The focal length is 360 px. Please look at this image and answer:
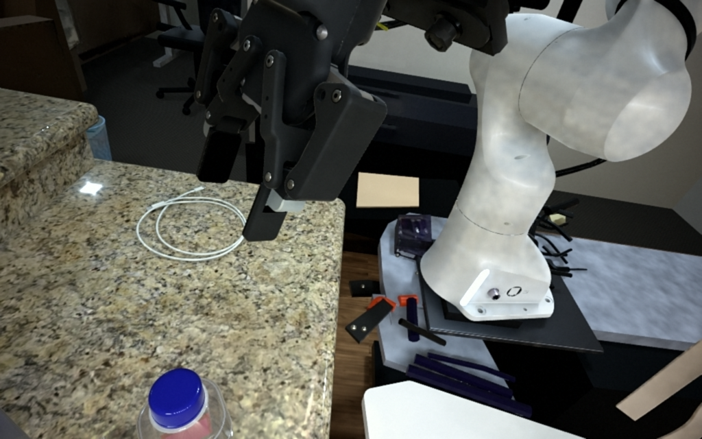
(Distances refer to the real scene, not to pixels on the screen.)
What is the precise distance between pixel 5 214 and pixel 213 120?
0.497 m

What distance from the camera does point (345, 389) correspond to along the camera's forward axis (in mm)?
1264

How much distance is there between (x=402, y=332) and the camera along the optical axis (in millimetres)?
551

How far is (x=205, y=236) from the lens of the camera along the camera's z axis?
58.7 cm

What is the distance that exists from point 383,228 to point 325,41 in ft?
3.861

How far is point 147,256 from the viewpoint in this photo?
21.03 inches

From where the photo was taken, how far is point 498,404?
466 mm

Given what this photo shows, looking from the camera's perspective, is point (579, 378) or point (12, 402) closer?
point (12, 402)

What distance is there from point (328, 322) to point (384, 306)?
80 millimetres

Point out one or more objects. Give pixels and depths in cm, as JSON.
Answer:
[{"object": "beige slats", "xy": [693, 362], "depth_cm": 29.4}, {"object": "white cable", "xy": [179, 197], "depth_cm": 64.1}]

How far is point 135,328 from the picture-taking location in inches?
17.49

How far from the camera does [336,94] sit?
0.153m

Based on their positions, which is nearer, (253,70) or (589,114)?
(253,70)

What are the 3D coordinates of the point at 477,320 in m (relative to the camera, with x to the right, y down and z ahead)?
(0.193, 0.154, 0.548)

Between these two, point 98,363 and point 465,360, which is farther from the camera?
point 465,360

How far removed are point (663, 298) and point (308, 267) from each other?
701 millimetres

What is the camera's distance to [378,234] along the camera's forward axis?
1.951 meters

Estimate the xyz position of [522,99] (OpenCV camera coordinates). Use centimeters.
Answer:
(19.5, -13.6, 40.8)
